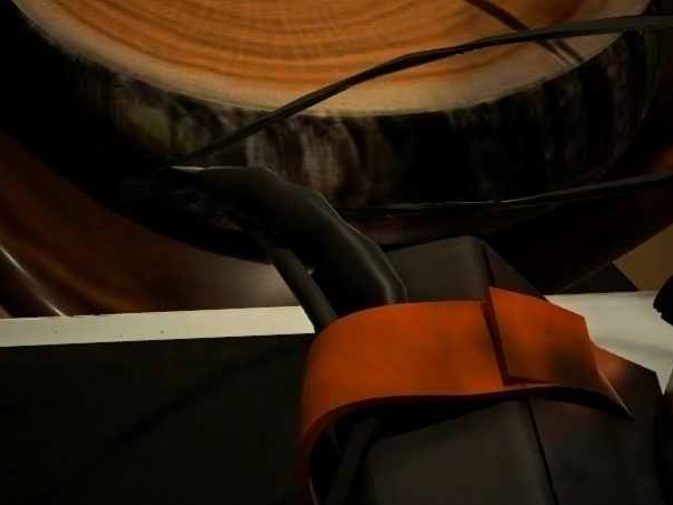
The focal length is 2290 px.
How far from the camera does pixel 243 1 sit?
1110mm

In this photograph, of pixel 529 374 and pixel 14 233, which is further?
pixel 14 233

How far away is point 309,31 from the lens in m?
1.095

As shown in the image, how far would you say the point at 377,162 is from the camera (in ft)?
3.516

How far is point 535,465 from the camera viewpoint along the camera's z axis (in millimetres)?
420

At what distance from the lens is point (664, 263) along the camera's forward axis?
1.863 metres

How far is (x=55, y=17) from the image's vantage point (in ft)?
3.615

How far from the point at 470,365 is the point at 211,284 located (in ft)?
2.245

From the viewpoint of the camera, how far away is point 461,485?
418mm

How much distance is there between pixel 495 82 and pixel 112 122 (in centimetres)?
18.3

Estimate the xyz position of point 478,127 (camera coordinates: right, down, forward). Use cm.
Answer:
(6.7, -5.9, 107.8)

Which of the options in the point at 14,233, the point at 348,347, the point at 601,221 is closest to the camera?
the point at 348,347

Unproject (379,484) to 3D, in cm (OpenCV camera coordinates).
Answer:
(0.8, 4.2, 42.0)

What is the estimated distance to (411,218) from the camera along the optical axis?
1096 millimetres

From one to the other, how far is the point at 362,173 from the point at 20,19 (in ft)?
0.610

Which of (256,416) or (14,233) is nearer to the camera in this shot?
(256,416)

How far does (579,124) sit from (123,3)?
0.747 ft

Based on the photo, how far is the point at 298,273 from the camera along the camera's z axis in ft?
1.477

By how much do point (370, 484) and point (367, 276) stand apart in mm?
43

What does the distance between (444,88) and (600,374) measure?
63.9 cm

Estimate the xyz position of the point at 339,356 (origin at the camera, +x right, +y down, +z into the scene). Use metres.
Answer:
(0.001, 0.019, 0.428)

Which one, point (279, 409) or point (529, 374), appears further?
point (279, 409)

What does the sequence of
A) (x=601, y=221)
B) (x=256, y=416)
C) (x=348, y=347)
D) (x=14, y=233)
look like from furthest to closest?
1. (x=601, y=221)
2. (x=14, y=233)
3. (x=256, y=416)
4. (x=348, y=347)
